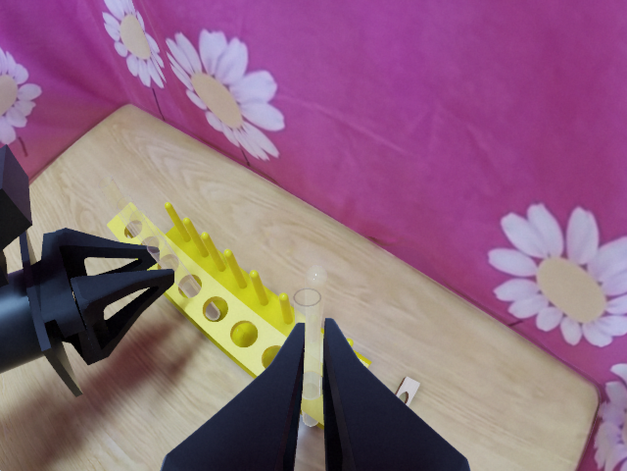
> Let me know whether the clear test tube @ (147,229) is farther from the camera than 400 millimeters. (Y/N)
N
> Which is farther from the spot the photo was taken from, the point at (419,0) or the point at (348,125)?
point at (348,125)
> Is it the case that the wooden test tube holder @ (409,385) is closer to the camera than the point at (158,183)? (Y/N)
Y
